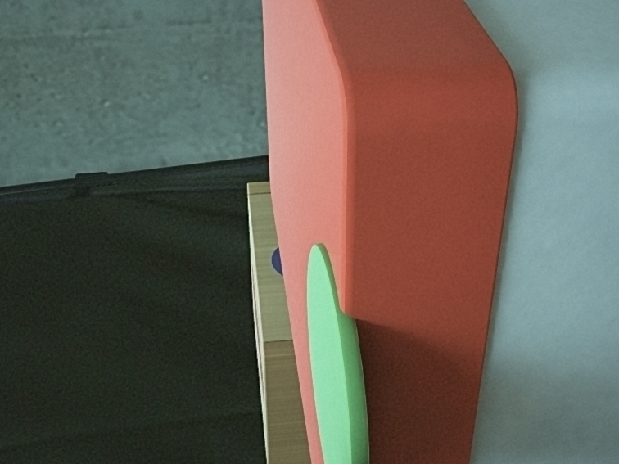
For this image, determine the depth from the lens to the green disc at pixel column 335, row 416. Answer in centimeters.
13.2

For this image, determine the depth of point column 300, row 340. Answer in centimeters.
20.5

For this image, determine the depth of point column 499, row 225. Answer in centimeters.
11.6

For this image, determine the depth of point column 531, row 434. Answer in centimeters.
14.4

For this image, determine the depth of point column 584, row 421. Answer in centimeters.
14.3

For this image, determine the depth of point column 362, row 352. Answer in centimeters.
12.6

